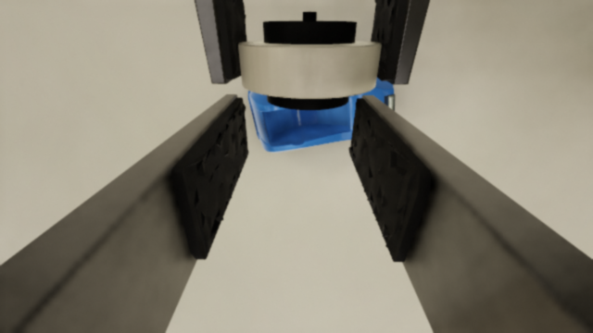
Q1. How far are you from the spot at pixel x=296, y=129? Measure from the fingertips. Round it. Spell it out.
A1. ten centimetres

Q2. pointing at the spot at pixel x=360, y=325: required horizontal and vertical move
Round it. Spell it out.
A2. right nine centimetres, down thirty-three centimetres

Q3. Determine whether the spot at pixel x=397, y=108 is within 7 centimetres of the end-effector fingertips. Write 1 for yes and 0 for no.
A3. 0

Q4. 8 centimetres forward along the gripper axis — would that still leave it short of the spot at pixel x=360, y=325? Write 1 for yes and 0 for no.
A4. 1

